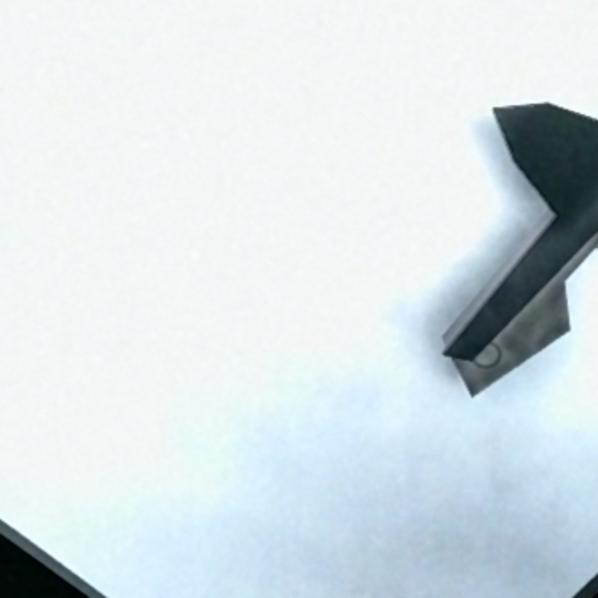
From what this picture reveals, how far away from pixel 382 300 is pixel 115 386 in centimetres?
5.5

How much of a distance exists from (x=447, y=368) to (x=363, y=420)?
0.064 ft

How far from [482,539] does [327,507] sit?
0.107ft

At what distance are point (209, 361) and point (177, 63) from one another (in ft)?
0.18

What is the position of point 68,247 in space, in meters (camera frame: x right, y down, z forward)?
(-0.042, -0.010, 0.118)

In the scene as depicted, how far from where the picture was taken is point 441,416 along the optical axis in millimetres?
116

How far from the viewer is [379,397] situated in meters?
0.12

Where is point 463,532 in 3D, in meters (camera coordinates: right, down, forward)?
(0.034, 0.048, 0.120)

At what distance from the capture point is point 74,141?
0.11 metres

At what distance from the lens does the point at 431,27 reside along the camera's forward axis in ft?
0.33

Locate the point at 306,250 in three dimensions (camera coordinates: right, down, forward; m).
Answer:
(0.002, -0.009, 0.112)

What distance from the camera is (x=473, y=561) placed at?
0.398 feet

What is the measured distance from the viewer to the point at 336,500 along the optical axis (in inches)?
4.81

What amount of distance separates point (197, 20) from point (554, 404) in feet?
0.32

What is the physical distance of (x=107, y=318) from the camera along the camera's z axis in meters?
0.12

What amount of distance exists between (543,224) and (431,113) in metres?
0.03

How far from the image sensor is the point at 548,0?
98 millimetres

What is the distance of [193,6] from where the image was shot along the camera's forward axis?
106 mm
